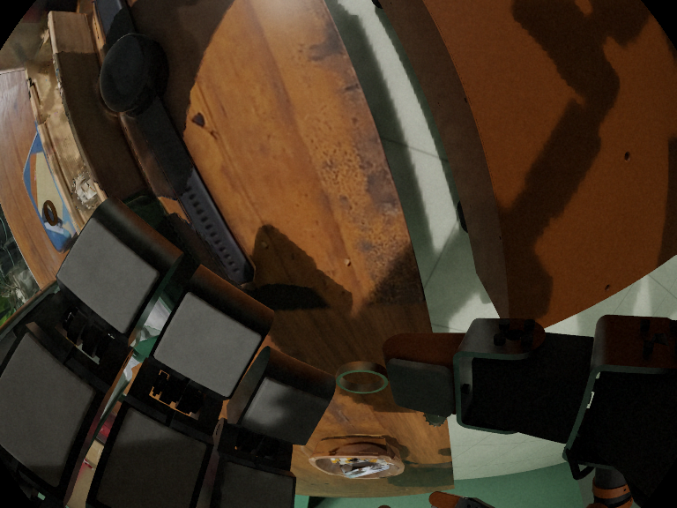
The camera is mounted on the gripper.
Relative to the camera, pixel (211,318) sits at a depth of 3 in.
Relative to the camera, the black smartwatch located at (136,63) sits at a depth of 3 in.
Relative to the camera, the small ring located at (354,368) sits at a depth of 4 in.
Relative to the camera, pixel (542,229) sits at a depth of 9 in.
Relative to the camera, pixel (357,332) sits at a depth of 7 in.
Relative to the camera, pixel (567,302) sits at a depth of 10 in.
